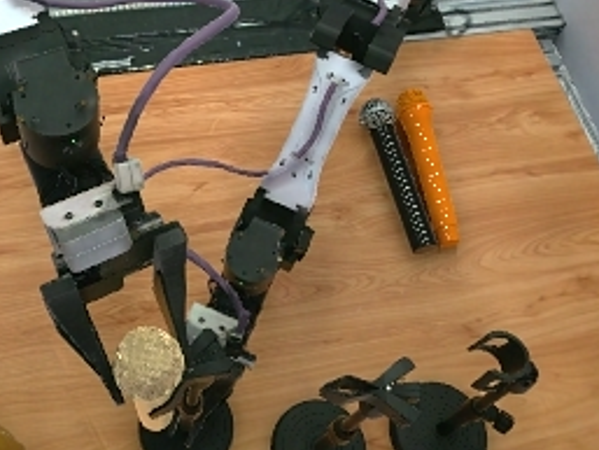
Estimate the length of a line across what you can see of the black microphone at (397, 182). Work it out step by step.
Actual size: about 23.4 cm
Edges: (370, 98), (421, 253)
Apparent size = sqrt((421 - 370)^2 + (253 - 98)^2) = 163 px
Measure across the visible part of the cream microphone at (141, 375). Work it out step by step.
Actual size: about 4.6 cm
Edges: (112, 369), (176, 384)
Apparent size = sqrt((176 - 112)^2 + (384 - 369)^2) = 66 px
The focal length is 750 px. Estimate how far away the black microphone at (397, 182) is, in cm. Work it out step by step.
Depth = focal length * actual size / apparent size = 750 * 23.4 / 163 = 107.7 cm
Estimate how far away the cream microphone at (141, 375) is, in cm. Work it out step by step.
Depth = focal length * actual size / apparent size = 750 * 4.6 / 66 = 52.3 cm
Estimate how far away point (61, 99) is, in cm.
50.8
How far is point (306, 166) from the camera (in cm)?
83.5
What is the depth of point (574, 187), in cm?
108.3
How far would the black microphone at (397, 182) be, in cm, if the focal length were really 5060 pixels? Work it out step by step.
Depth = focal length * actual size / apparent size = 5060 * 23.4 / 163 = 726.4 cm
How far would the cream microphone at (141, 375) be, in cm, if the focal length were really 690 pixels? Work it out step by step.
Depth = focal length * actual size / apparent size = 690 * 4.6 / 66 = 48.1 cm
